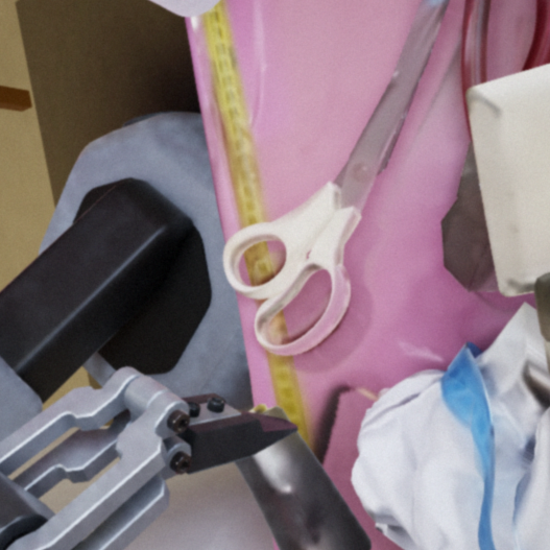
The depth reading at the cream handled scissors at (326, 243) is 36.8 centimeters.
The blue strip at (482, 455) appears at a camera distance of 26.8 centimeters.
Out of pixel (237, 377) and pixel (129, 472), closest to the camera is pixel (129, 472).
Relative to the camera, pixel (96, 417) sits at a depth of 15.9 centimeters.
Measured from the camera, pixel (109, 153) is 106.8 centimeters away.
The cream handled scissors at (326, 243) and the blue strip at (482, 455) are 15.0 centimeters apart.
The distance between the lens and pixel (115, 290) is 92.9 centimeters.
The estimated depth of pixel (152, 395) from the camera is 15.8 centimeters.
